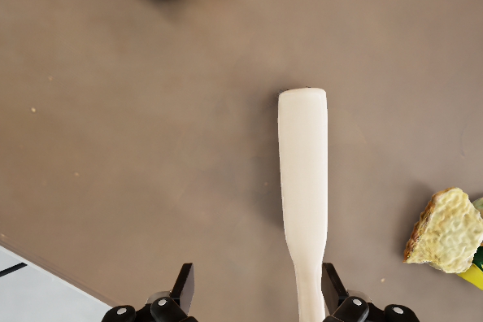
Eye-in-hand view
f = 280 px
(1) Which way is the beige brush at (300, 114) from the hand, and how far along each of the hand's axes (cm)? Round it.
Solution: To touch the beige brush, the robot must shift its gripper 3 centimetres right, 11 centimetres up and 4 centimetres forward.
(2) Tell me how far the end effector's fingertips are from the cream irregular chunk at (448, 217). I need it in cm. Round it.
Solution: From the end effector fingertips to the cream irregular chunk at (448, 217) it is 19 centimetres.
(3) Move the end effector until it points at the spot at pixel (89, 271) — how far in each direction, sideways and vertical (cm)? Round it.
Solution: The end effector points straight at the spot at pixel (89, 271) after shifting 18 centimetres left and 6 centimetres down.
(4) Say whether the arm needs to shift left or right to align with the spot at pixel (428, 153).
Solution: The spot at pixel (428, 153) lies to the gripper's right.
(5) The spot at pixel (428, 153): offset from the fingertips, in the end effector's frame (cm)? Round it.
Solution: Measured from the fingertips in the gripper's own frame, the spot at pixel (428, 153) lies 17 centimetres right, 7 centimetres up and 9 centimetres forward.
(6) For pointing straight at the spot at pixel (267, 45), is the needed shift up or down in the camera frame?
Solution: In the wrist camera image, pointing straight at the spot at pixel (267, 45) requires the gripper to move up.
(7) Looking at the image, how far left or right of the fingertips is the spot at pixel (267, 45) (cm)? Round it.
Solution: The left-right offset of the spot at pixel (267, 45) with respect to the end effector is 1 centimetre right.
